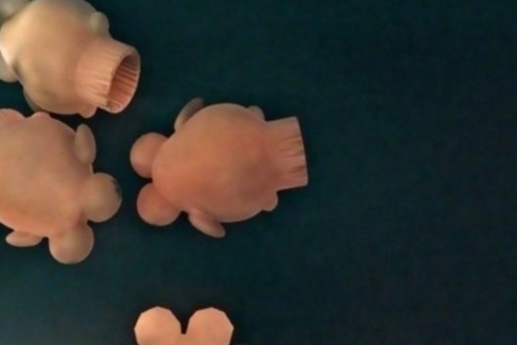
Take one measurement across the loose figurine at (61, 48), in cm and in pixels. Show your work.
Physical size ≈ 2.8 cm
Opposite edges: (23, 89), (97, 11)
Apparent size = √((97 - 23)² + (89 - 11)²) = 108 px
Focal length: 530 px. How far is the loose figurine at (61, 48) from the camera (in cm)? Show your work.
Distance from the camera = focal length × physical size / apparent size = 530 × 2.8 / 108 = 13.7 cm
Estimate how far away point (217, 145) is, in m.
0.13
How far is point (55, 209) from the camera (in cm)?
12.7
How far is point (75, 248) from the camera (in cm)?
12.9
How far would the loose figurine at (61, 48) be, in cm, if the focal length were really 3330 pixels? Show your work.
Distance from the camera = focal length × physical size / apparent size = 3330 × 2.8 / 108 = 86.3 cm
